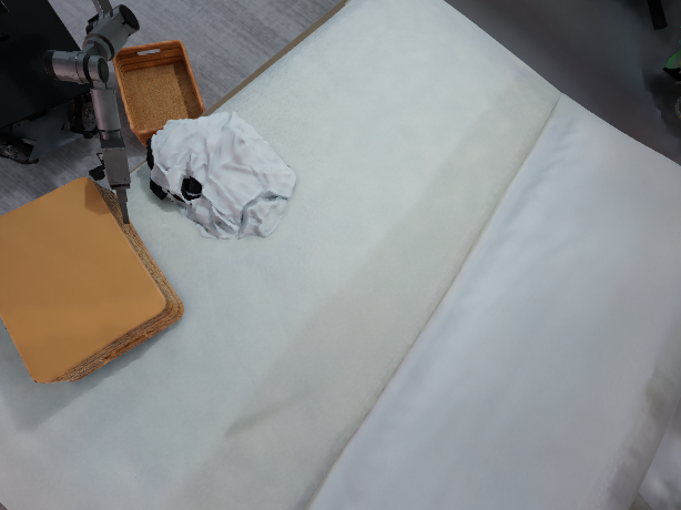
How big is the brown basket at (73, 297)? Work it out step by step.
Actual size: about 39.2 cm
Edges: (33, 200), (116, 357)
Size in the image = sqrt((116 - 33)^2 + (357 - 200)^2) = 178 px
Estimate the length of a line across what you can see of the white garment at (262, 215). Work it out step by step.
Actual size: about 11.4 cm
Edges: (259, 236), (266, 197)
Size in the image = sqrt((266 - 259)^2 + (236 - 197)^2) = 40 px
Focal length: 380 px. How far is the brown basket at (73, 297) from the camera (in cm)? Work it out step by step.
Distance from the camera = focal length * actual size / size in the image = 380 * 39.2 / 178 = 83.7 cm
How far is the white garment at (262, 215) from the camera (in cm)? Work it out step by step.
Distance from the camera = focal length * actual size / size in the image = 380 * 11.4 / 40 = 108.3 cm
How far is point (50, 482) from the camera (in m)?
0.834
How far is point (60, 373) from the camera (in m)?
0.739
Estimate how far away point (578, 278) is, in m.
1.068
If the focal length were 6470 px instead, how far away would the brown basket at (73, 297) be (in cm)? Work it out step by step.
Distance from the camera = focal length * actual size / size in the image = 6470 * 39.2 / 178 = 1424.9 cm
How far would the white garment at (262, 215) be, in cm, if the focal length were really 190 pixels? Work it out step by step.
Distance from the camera = focal length * actual size / size in the image = 190 * 11.4 / 40 = 54.1 cm
